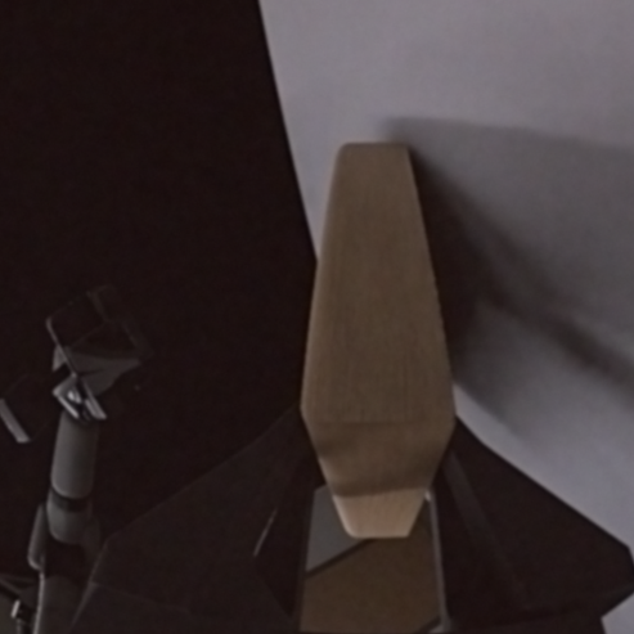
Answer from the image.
Where along the depth axis is the spot at pixel column 50, row 130, counting from the camera?
around 66.6 centimetres

Between the spot at pixel column 353, row 122 and the spot at pixel column 287, row 225, what's closest to the camera?
the spot at pixel column 353, row 122

In this picture, how far from the camera is the spot at pixel column 558, row 148?
around 8.0 centimetres

Estimate the distance from the camera to the spot at pixel column 85, row 319.
around 30.2 centimetres

